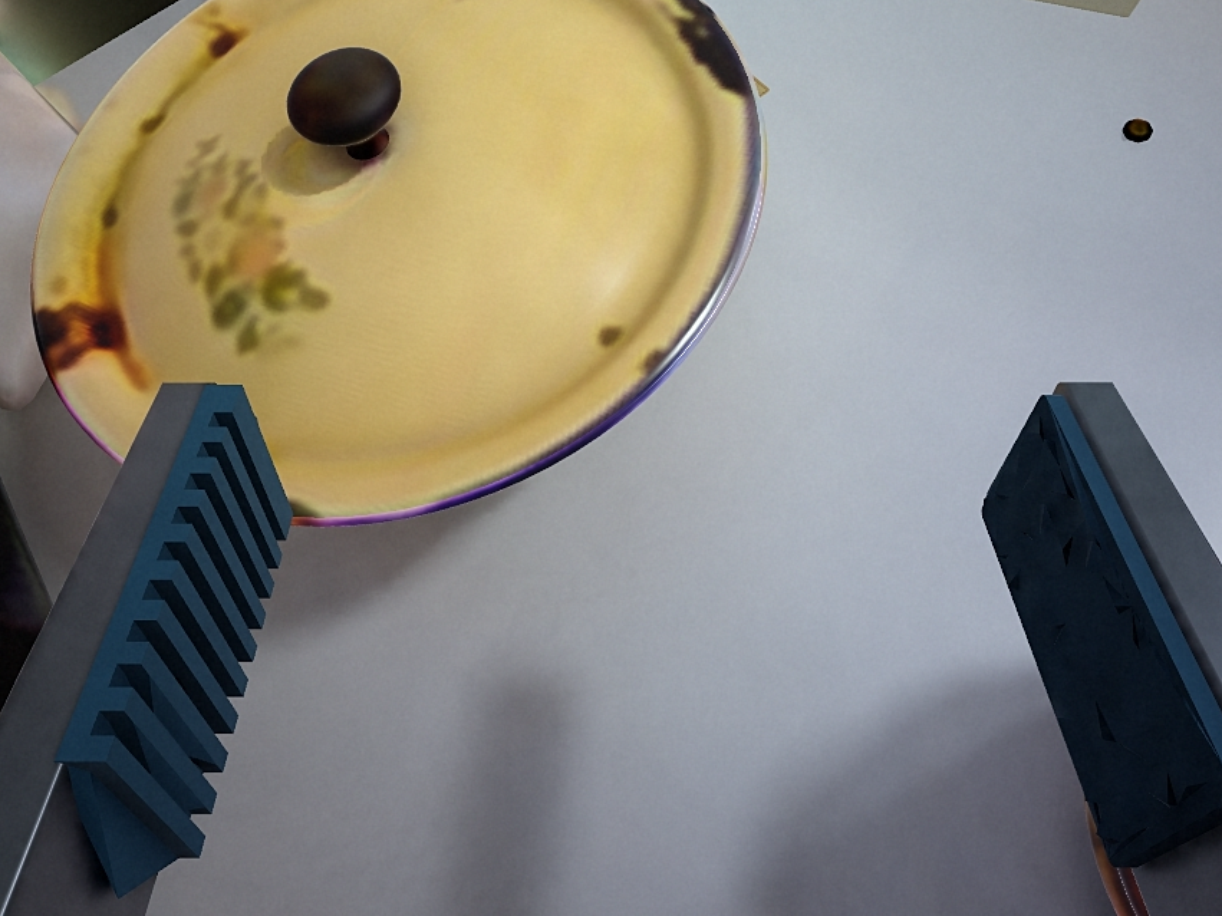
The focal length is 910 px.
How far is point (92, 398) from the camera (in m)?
0.174
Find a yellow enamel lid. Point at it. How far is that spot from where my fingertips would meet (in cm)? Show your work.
Where the fingertips would meet: pixel (634, 455), depth ≈ 10.7 cm
Yellow enamel lid: pixel (330, 203), depth ≈ 17.7 cm
Ahead = object depth − fingertip depth = 17.7 − 10.7 = 7.0 cm
Right of the fingertips ≈ -5.5 cm
Down from the fingertips ≈ -4.2 cm
Straight-line distance = √(ahead² + right² + down²) = √(7.0² + (-5.5)² + (-4.2)²) = 9.8 cm
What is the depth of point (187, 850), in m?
0.086
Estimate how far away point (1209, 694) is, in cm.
7.5
